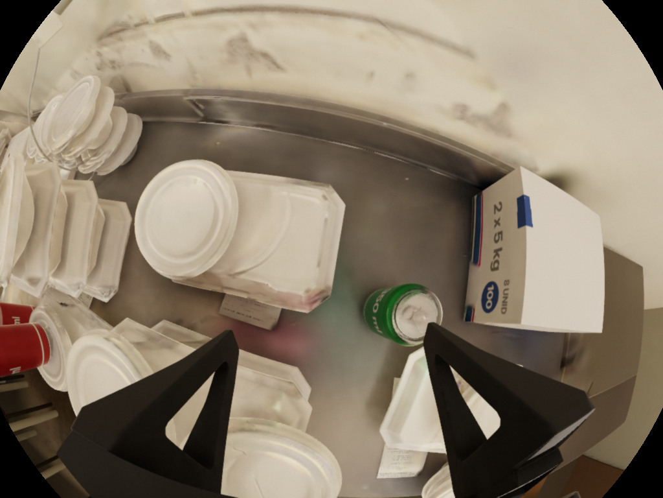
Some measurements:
### Quick one: depth of the white carton @ (x=564, y=292)? Reply in plain English.
That's 9.5 in.

### camera to the white bowl @ (x=78, y=118) distance pls
Reply in plain English.
Looks like 7.4 in.

### Tell me the distance from the viewpoint to the spot at (x=159, y=104). Reply in plain English.
It's roughly 13.6 in from the lens.

### Estimate depth: the green can @ (x=412, y=311). Reply in plain English.
9.2 in from the camera.

